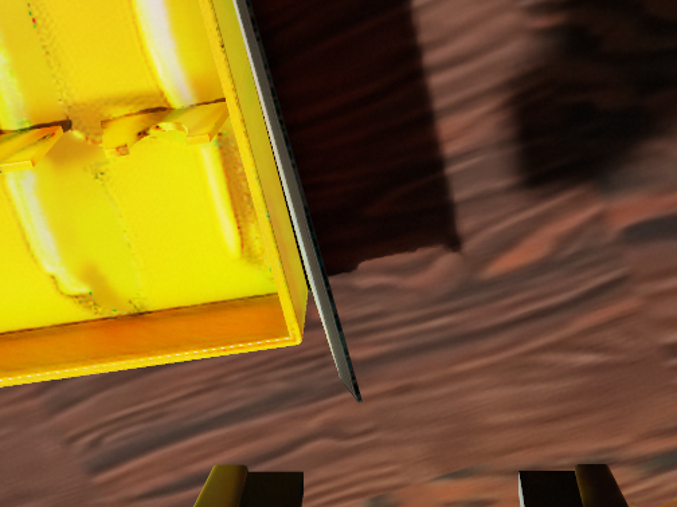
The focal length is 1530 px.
**Question:** In this image, is the spot at (378, 109) over 0.7 m away from the camera? Answer in JSON.
**Answer:** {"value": false}

**Question:** Distance of the spot at (309, 451) from camera < 0.65 m? Answer in JSON.
**Answer:** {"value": true}

**Question:** The spot at (204, 93): less than 0.5 m from camera? Answer in JSON.
**Answer:** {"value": true}

**Question:** What's the range from the camera to the spot at (152, 235), in m? Answer in JSON.
**Answer:** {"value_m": 0.280}

**Question:** How far away does the spot at (167, 232) sit from the point where this was shot, in m? Answer in JSON.
**Answer:** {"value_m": 0.279}

**Question:** distance from camera to the spot at (482, 364), in m? Answer in JSON.
**Answer:** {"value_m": 0.300}

